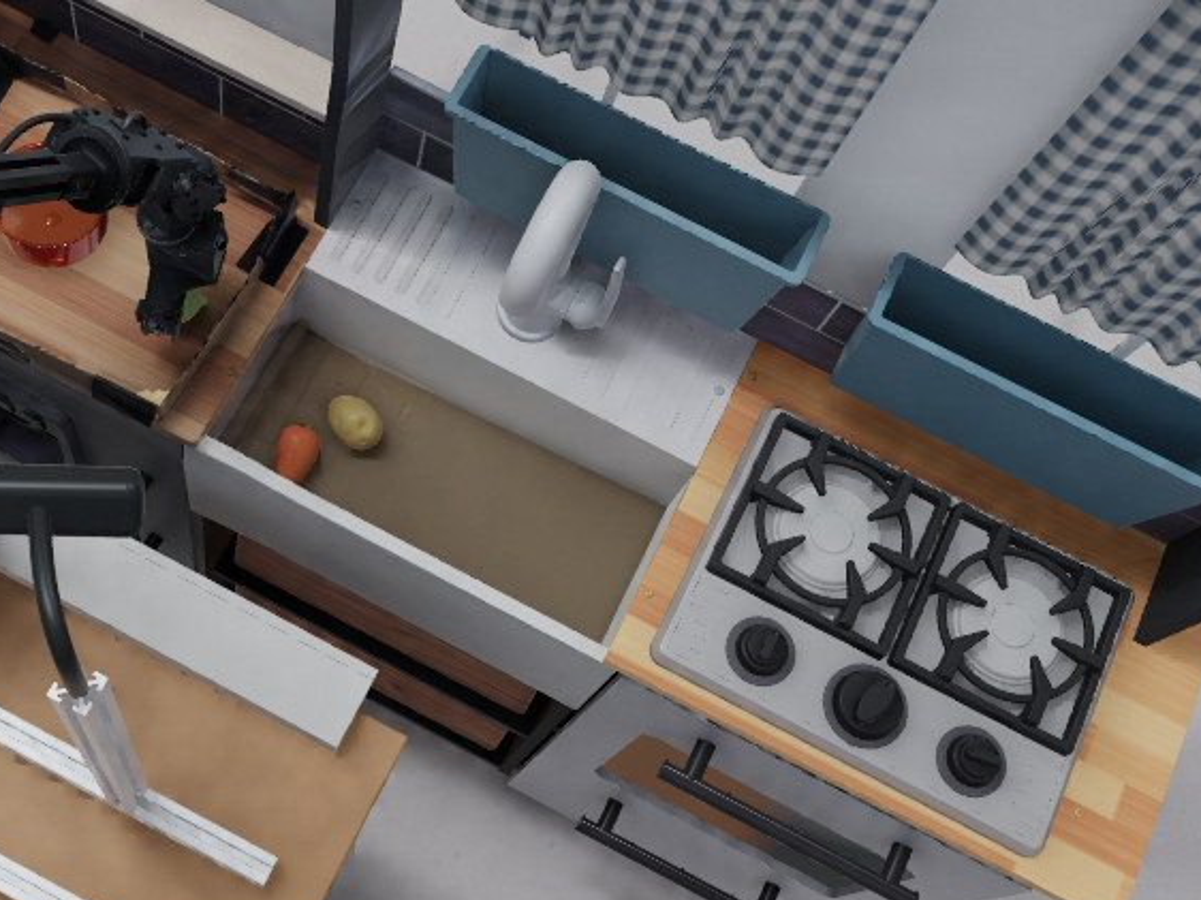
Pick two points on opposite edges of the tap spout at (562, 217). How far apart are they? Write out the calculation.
True span ~ 10.3 cm
Edges: (513, 316), (590, 162)
Span in pixels = sqrt((590 - 513)**2 + (316 - 162)**2) = 172 px
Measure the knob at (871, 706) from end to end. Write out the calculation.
True span ~ 4.7 cm
Edges: (833, 693), (901, 716)
Span in pixels = sqrt((901 - 833)**2 + (716 - 693)**2) = 72 px
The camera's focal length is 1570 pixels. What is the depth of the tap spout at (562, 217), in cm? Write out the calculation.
Distance = focal length * true span / span in pixels = 1570 * 10.3 / 172 = 94.0 cm
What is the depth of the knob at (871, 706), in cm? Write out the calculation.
Distance = focal length * true span / span in pixels = 1570 * 4.7 / 72 = 102.5 cm
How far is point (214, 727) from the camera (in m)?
1.055
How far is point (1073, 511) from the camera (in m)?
1.150
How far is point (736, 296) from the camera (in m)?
1.056
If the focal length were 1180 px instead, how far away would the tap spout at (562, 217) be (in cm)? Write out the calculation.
Distance = focal length * true span / span in pixels = 1180 * 10.3 / 172 = 70.7 cm
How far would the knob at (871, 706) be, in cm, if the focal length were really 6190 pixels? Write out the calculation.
Distance = focal length * true span / span in pixels = 6190 * 4.7 / 72 = 404.1 cm
